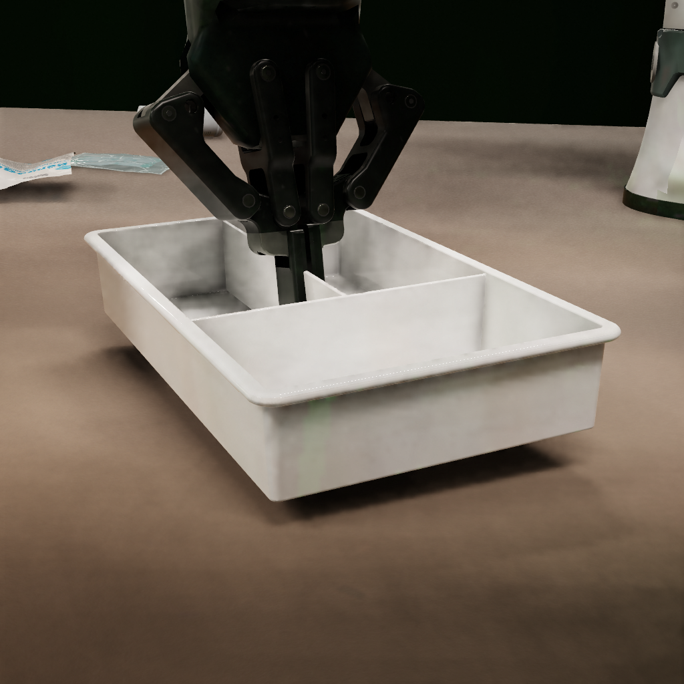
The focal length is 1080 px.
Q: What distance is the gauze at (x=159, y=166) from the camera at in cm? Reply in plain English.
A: 106.8 centimetres.
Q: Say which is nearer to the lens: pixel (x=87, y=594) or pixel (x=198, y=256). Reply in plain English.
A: I'd say pixel (x=87, y=594).
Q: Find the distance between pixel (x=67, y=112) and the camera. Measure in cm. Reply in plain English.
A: Roughly 156.0 centimetres.
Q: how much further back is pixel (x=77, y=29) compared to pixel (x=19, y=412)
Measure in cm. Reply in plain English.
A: It's 136.6 centimetres deeper.
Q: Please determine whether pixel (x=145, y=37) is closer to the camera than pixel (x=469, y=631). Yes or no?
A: no
